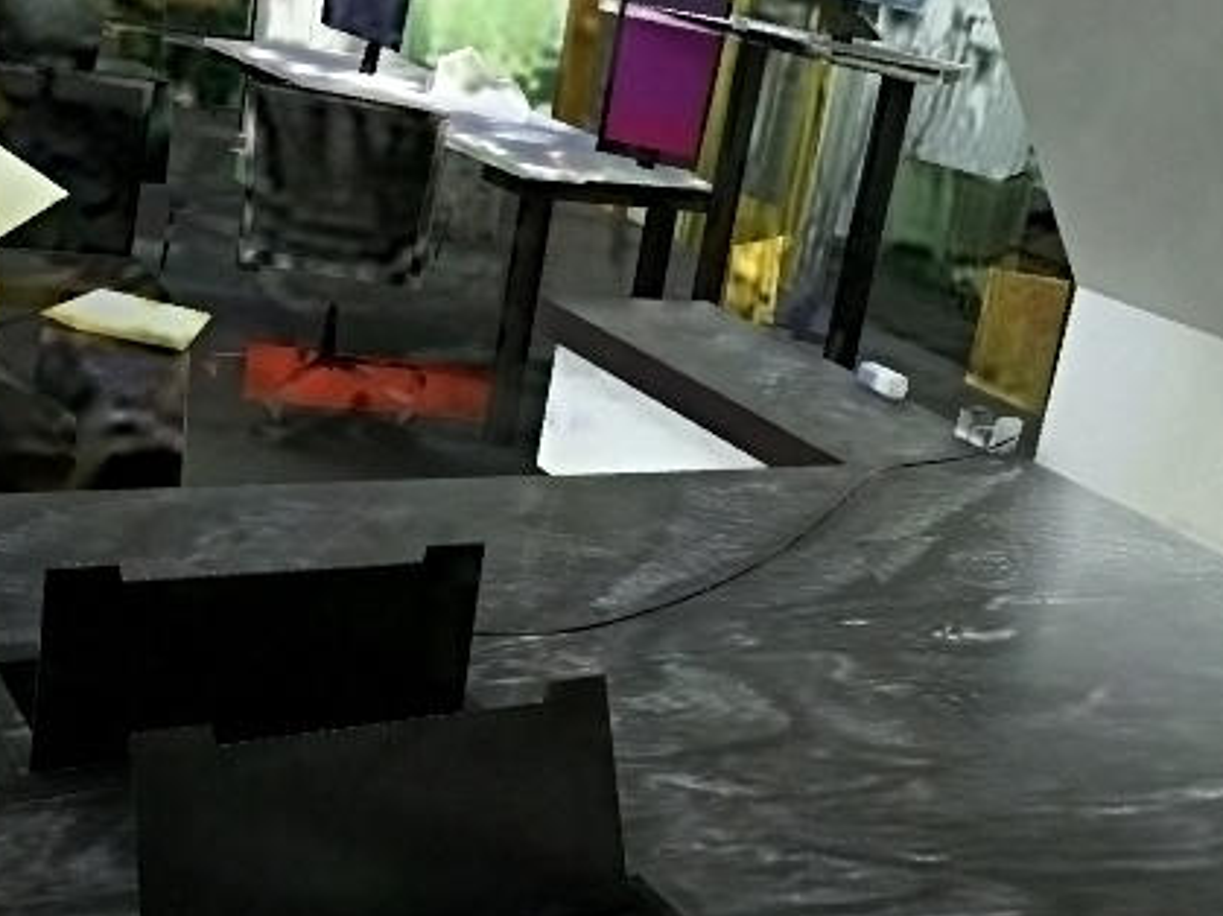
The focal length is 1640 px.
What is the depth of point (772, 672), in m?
0.93
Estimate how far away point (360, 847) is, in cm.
62.6
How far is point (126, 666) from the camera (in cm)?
69.6
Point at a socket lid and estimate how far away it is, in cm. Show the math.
Position in the image: (319, 815)
Edge pixels: (137, 859), (618, 799)
Size in the image = √((618 − 137)² + (859 − 799)²) = 485 px
Physical size ≈ 19.4 cm
Depth = focal length × physical size / size in the image = 1640 × 19.4 / 485 = 65.6 cm
